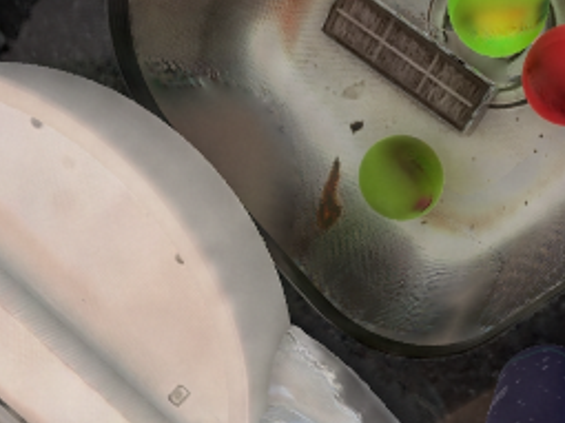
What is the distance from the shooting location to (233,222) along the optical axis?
35.2 cm

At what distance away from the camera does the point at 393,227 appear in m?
0.469

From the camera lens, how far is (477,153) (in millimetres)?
435

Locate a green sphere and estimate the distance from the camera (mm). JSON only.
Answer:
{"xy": [413, 189], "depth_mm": 403}

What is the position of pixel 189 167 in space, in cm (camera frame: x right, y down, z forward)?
(-4.2, -2.4, 35.5)

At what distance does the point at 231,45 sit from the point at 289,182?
0.118 m

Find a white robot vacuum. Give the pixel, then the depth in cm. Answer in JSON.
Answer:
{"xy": [12, 189], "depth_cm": 37.2}

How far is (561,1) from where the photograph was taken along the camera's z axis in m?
0.372

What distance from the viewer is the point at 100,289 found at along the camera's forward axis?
14.21 inches

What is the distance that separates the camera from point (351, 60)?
0.474 m

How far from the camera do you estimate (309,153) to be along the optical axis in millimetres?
472

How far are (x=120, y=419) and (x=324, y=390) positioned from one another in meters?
0.115

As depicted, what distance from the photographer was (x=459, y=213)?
0.453 m

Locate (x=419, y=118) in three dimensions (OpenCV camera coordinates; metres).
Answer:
(0.124, -0.080, 0.455)
